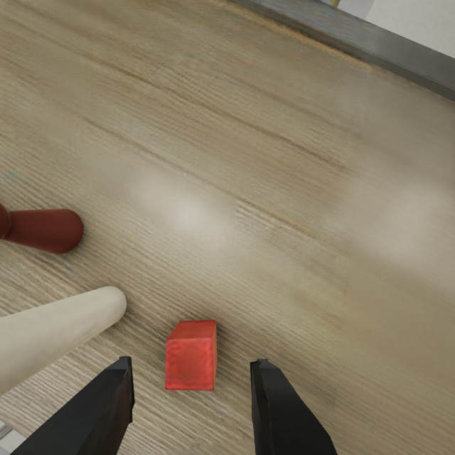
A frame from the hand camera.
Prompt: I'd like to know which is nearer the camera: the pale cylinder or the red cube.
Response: the pale cylinder

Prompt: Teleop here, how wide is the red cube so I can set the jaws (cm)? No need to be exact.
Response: 3 centimeters

